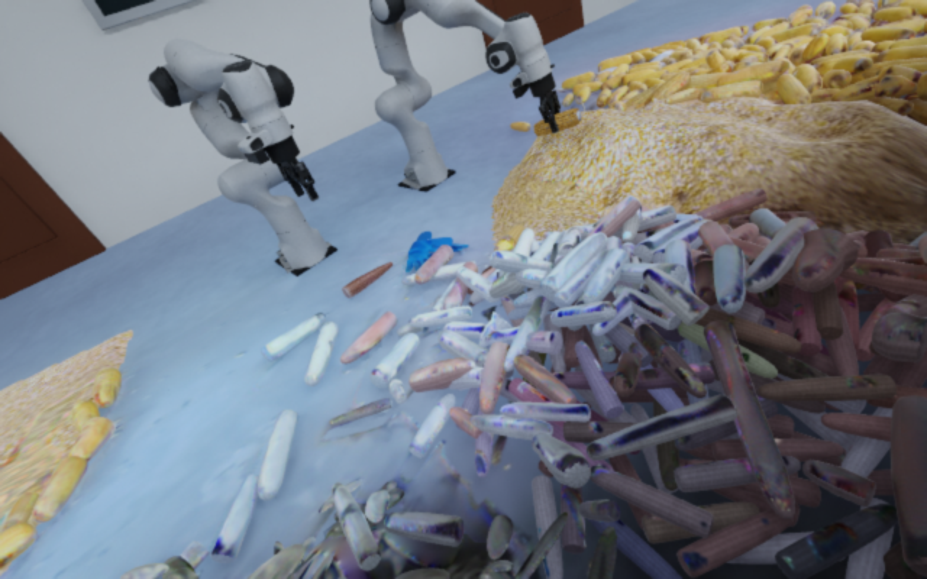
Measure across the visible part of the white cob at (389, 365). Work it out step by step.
Physical span ≈ 15.3 cm
Opposite edges: (373, 384), (418, 336)
Span in the image = sqrt((418 - 373)^2 + (384 - 336)^2) = 66 px
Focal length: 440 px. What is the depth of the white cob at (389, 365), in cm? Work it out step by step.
Depth = focal length * physical span / span in the image = 440 * 15.3 / 66 = 102.0 cm
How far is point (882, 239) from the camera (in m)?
0.759
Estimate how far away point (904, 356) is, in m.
0.569
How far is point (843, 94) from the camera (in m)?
1.218
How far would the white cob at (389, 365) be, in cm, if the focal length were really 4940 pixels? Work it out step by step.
Depth = focal length * physical span / span in the image = 4940 * 15.3 / 66 = 1145.2 cm
